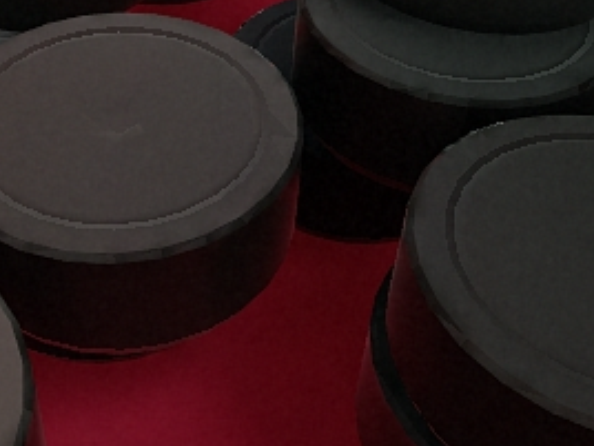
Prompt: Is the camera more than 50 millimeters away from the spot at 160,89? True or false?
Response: True

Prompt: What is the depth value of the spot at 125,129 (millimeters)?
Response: ~86 millimeters

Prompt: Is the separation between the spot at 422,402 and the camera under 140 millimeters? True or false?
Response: True

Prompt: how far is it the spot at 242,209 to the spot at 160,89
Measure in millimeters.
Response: ~17 millimeters

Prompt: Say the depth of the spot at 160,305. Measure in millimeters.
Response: ~81 millimeters

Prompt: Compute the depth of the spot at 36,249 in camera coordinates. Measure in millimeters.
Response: ~76 millimeters

